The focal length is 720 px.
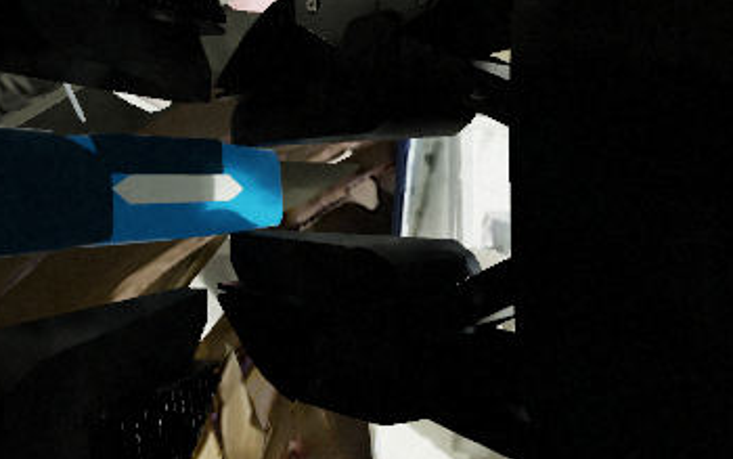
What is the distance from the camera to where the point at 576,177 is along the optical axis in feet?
0.347

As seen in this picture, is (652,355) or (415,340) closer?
(652,355)

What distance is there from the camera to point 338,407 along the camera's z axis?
0.572 feet

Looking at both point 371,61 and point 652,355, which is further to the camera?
point 371,61

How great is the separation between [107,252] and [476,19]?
0.826 feet

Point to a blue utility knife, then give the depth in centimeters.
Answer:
(193, 189), 19.8 centimeters

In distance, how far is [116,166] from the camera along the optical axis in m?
0.183

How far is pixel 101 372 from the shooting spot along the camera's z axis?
139 mm

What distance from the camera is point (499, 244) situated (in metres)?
0.408

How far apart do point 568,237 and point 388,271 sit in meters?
0.056

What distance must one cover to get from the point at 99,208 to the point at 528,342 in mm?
111

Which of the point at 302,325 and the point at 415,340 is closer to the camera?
the point at 415,340

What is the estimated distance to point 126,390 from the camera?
0.150 meters

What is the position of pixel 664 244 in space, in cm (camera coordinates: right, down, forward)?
(4.1, 0.2, 9.6)

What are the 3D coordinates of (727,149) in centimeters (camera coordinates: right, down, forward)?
(4.7, -1.0, 8.9)

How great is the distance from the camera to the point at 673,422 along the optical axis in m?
0.098

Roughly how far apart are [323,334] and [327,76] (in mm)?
61

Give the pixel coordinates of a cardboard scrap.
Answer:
(235,449)

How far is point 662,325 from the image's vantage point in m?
0.098
